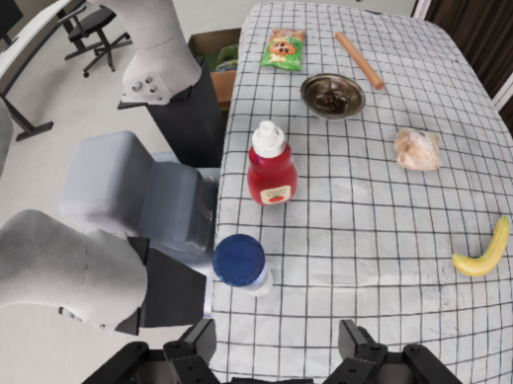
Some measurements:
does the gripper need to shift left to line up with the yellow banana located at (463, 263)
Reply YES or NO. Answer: NO
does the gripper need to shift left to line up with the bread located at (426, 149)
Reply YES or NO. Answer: NO
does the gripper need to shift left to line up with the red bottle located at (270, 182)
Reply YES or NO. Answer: YES
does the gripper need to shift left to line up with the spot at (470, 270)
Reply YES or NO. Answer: NO
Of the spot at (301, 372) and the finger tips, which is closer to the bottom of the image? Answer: the spot at (301, 372)
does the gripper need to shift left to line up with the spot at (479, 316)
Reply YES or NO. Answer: NO
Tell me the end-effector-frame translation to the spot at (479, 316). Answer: right by 359 mm, then down by 104 mm, then forward by 211 mm
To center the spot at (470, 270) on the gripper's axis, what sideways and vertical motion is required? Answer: right by 322 mm, then down by 17 mm
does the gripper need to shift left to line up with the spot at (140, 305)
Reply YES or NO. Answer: YES
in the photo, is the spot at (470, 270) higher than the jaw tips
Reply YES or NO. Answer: YES
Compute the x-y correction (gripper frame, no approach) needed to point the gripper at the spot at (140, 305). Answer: left by 235 mm, then down by 73 mm
